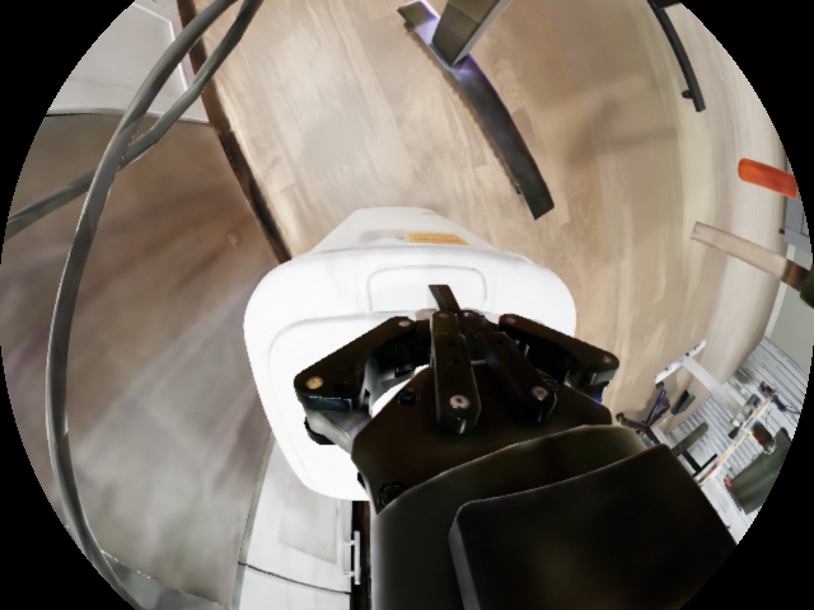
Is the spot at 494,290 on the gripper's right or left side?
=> right
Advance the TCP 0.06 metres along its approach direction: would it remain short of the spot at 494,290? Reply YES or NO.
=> NO
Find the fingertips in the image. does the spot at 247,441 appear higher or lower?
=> lower
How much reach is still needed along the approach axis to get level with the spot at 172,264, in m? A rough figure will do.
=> 0.18 metres
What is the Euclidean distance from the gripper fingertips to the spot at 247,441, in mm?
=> 384 millimetres
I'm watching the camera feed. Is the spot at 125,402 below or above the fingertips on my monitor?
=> below
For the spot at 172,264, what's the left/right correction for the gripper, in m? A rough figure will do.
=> 0.35 metres left
